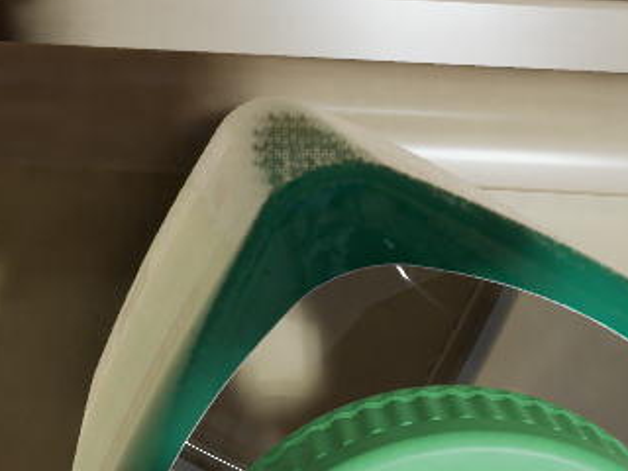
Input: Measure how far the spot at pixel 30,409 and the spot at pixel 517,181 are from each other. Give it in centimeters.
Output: Roughly 12.1 centimeters.
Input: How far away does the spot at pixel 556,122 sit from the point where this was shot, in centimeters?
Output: Maybe 33.9 centimeters.
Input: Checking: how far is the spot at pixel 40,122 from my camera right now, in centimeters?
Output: 32.7 centimeters or so.
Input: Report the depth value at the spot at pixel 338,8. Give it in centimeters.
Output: 64.5 centimeters, roughly.
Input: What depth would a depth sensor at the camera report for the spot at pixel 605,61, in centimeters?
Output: The spot at pixel 605,61 sits about 65.8 centimeters away.
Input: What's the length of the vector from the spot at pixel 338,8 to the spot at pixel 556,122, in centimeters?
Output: Approximately 31.7 centimeters.
